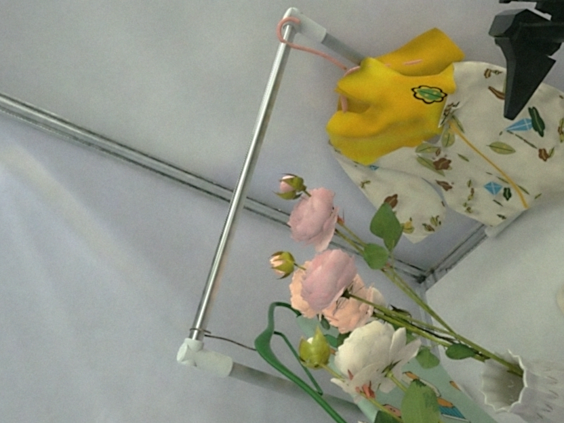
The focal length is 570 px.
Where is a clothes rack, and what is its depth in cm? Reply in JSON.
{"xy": [264, 114], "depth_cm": 73.5}
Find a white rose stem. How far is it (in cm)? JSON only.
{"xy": [365, 354], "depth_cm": 45.9}
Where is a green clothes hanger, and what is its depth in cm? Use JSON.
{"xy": [266, 350], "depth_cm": 67.9}
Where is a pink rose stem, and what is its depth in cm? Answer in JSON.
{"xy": [333, 272], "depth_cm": 57.8}
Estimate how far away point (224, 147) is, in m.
1.044
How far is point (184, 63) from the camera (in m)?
0.928
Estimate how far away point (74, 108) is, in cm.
97.5
